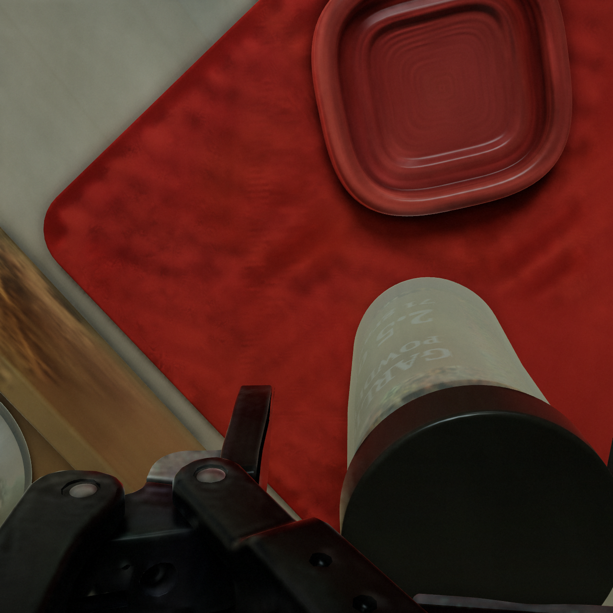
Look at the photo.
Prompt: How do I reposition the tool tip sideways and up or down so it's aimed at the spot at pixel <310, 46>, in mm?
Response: 29mm to the left; 84mm up

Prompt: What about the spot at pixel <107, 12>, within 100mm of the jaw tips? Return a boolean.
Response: false

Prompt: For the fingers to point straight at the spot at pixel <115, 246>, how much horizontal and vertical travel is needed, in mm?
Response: 88mm to the left; 28mm up

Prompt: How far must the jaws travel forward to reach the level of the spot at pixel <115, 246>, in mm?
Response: 61mm

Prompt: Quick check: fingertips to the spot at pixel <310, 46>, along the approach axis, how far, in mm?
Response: 62mm

